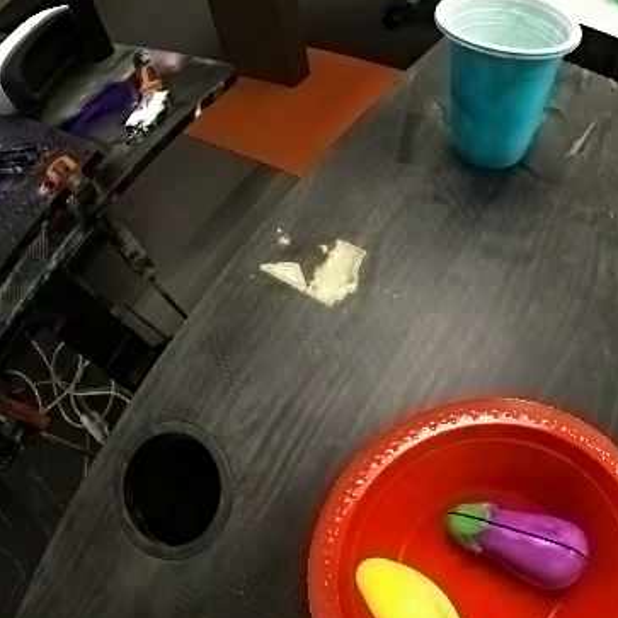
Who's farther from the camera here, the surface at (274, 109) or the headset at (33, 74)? The surface at (274, 109)
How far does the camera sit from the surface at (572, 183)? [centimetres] 33.4 cm
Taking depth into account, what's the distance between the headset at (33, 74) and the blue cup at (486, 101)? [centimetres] 55.3 cm
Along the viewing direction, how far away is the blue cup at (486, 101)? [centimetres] 29.0 cm
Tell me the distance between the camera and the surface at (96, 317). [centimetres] 58.7 cm
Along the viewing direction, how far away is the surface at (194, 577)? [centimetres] 25.6 cm
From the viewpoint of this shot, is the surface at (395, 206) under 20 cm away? No
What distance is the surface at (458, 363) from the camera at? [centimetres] 28.4 cm
